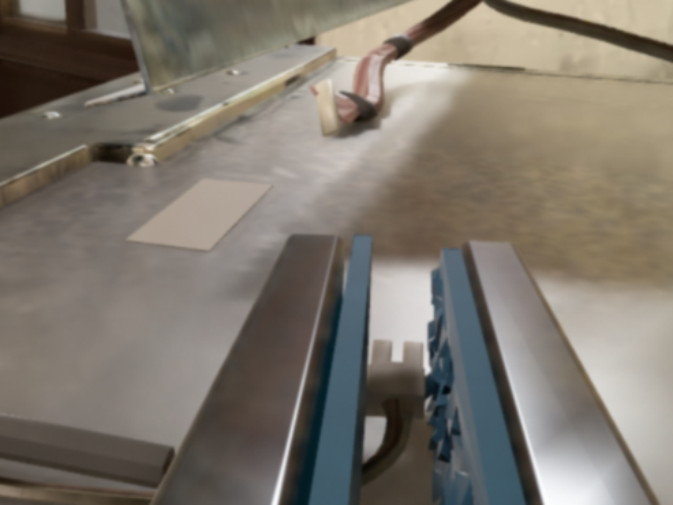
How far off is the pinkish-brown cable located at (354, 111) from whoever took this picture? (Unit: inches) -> ~10.1 in
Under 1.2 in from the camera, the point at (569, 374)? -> no
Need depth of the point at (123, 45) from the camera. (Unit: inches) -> ~39.8 in
